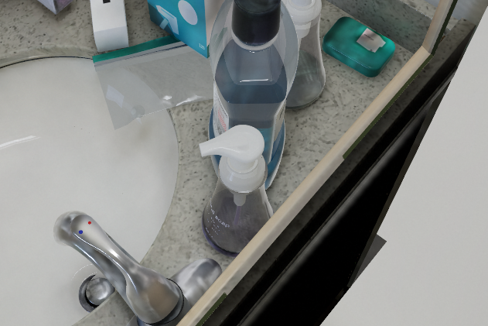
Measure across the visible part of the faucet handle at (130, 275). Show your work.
Actual size ≈ 12.5 cm
Endpoints: (73, 218), (168, 313)
Size in pixels = sqrt((168 - 73)^2 + (313 - 218)^2) = 134 px
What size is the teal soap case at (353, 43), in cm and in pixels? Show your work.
Actual size ≈ 8.1 cm
Endpoints: (329, 29), (387, 63)
Size in pixels = sqrt((387 - 329)^2 + (63 - 29)^2) = 67 px
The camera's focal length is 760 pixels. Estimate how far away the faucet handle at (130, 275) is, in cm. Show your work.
Distance = focal length * actual size / size in pixels = 760 * 12.5 / 134 = 70.9 cm
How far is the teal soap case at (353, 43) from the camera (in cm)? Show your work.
Distance = focal length * actual size / size in pixels = 760 * 8.1 / 67 = 91.9 cm
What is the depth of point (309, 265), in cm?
96.6
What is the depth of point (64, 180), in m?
1.010
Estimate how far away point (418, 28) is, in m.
0.893
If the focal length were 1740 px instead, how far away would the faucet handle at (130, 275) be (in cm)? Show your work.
Distance = focal length * actual size / size in pixels = 1740 * 12.5 / 134 = 162.3 cm
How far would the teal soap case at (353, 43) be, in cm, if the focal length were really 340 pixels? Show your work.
Distance = focal length * actual size / size in pixels = 340 * 8.1 / 67 = 41.1 cm
